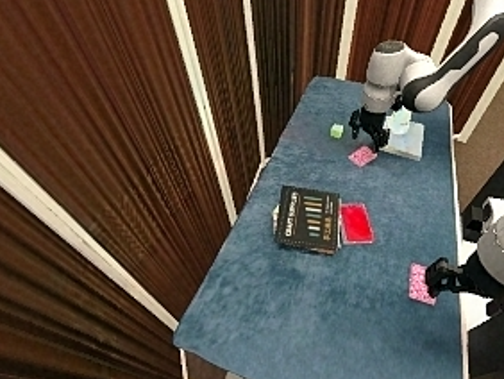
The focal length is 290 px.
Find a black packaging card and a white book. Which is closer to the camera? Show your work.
Black packaging card: pixel (295, 226), depth ~ 78.6 cm
White book: pixel (401, 145), depth ~ 101.9 cm
Comparison: 78.6 < 101.9
Answer: black packaging card
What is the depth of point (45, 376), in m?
0.452
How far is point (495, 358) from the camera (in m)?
0.778
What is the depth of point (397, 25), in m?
1.494
